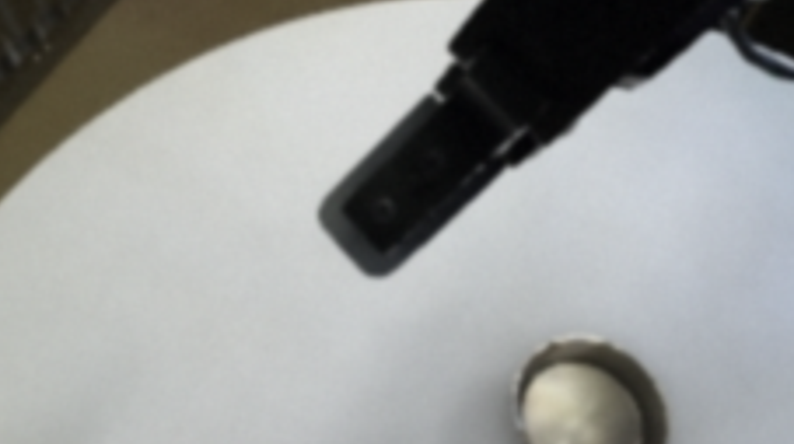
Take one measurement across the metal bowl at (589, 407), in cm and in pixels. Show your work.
Physical span ~ 9.3 cm
Edge pixels: (514, 414), (667, 414)
Apparent span = 667 - 514 = 153 px
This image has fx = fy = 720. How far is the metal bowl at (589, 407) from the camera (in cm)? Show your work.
Depth = focal length * physical span / apparent span = 720 * 9.3 / 153 = 43.8 cm
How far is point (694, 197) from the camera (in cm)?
54.8
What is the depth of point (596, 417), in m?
0.470
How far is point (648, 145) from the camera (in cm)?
57.3
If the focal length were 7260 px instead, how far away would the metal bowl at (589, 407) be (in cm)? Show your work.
Depth = focal length * physical span / apparent span = 7260 * 9.3 / 153 = 441.3 cm
